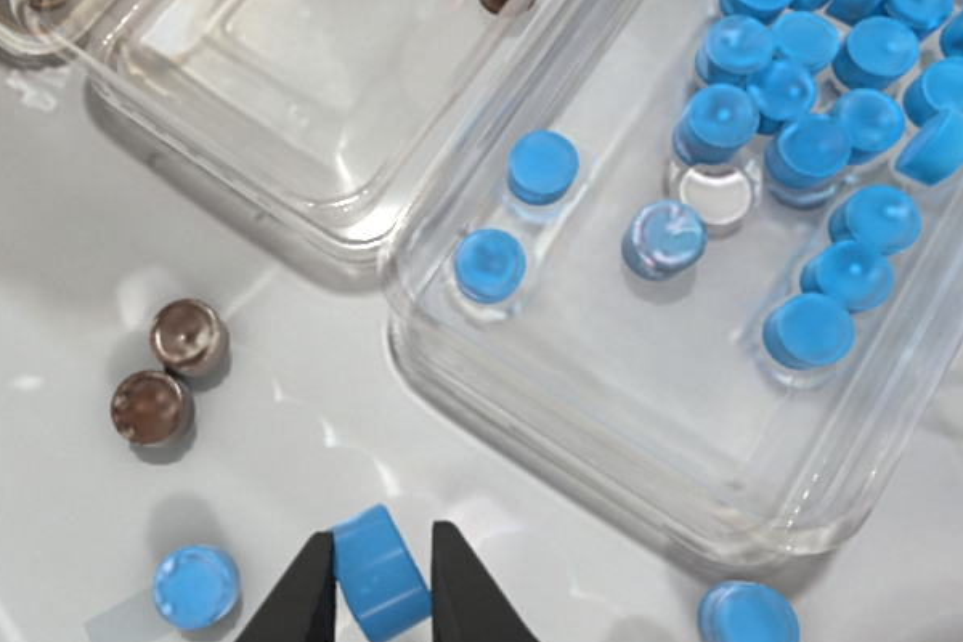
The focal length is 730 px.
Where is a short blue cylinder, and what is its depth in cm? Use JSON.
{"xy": [379, 556], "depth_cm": 10.9}
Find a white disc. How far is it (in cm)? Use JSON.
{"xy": [729, 195], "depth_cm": 19.9}
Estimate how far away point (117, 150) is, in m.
0.222
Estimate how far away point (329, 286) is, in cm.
20.8
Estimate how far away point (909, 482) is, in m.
0.185
